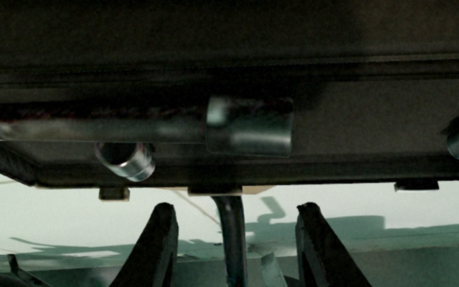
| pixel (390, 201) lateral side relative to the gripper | right |
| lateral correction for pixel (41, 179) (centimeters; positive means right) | -13 |
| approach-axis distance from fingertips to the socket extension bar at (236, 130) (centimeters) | 5 |
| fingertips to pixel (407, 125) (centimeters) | 14 |
